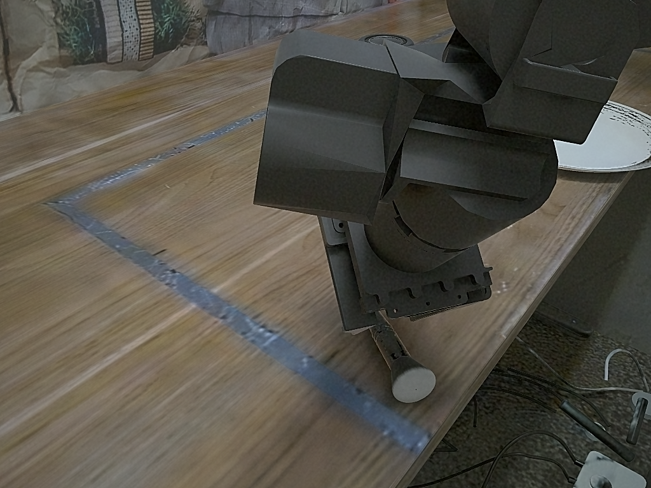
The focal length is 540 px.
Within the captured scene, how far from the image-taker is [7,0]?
2.279 feet

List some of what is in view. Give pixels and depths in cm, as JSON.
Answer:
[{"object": "black makeup brush", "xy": [409, 382], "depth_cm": 35.8}]

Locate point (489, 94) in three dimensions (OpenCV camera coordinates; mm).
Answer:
(61, -56, 201)

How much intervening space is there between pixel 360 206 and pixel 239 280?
28.3 centimetres

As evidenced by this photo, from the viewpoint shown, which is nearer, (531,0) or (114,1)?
(531,0)

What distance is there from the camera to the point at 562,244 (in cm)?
52.6

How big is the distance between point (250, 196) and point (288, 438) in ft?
1.03

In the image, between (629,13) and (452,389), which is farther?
(452,389)

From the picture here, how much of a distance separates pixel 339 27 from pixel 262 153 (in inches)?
43.50

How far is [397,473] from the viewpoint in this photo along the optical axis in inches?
12.98

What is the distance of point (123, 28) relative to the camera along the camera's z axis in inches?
33.36

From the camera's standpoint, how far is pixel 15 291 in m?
0.47

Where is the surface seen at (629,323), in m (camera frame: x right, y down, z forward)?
(0.888, 0.233, 1.567)

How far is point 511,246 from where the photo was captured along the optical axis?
524mm

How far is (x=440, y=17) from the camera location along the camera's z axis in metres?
1.28

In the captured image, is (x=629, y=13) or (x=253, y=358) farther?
(x=253, y=358)

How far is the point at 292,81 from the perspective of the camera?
7.66 inches

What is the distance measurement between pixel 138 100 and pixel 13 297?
1.514 ft
